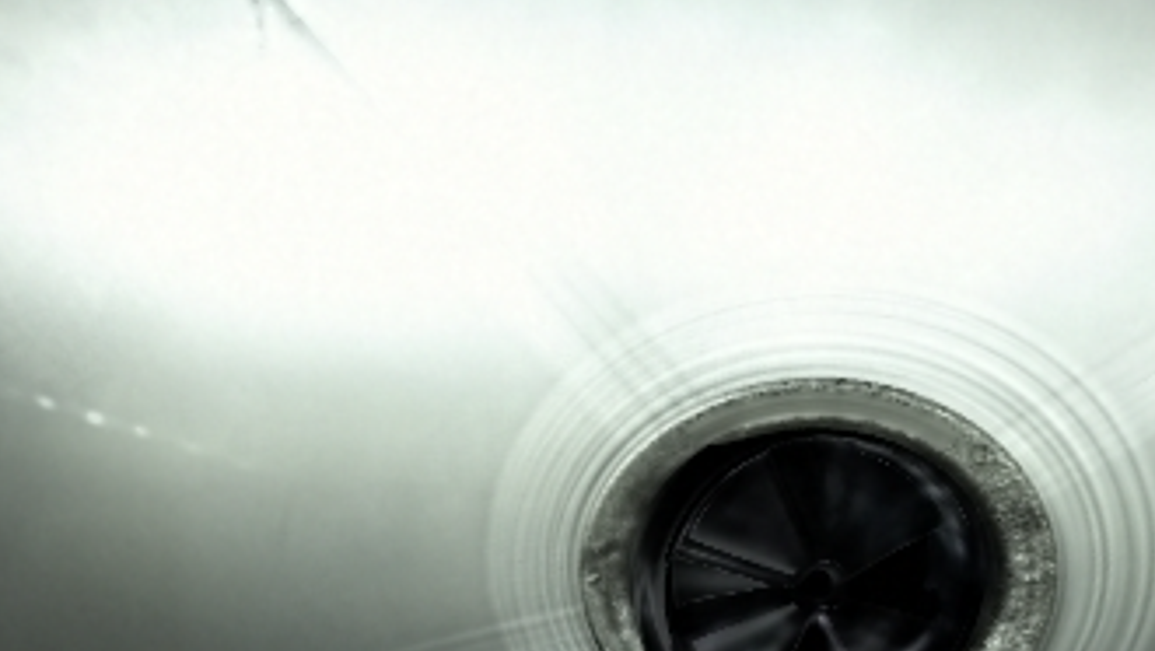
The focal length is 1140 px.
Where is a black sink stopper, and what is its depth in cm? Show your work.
Position in the image: (890, 551)
Edge pixels: (630, 589), (983, 589)
Size in pixels = 983 − 630 = 353 px
True size ≈ 8.9 cm
Distance = focal length × true size ÷ size in pixels = 1140 × 8.9 ÷ 353 = 28.7 cm
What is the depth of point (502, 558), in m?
0.285
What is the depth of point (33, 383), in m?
0.273
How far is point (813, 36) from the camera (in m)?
0.213
